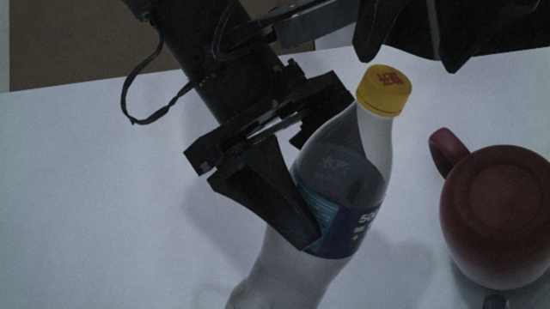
Prompt: Has the red mug @ [510, 256] got more than 1500 millimetres of space between it and the camera?
Options: Yes | No
Response: No

Prompt: How far does the camera sit from the surface at [394, 172]?
Options: 1125 millimetres | 521 millimetres
Response: 1125 millimetres

Prompt: Work out how far the surface at [305, 218] is from the camera's viewpoint.
Options: 411 millimetres | 1964 millimetres | 899 millimetres
Response: 899 millimetres

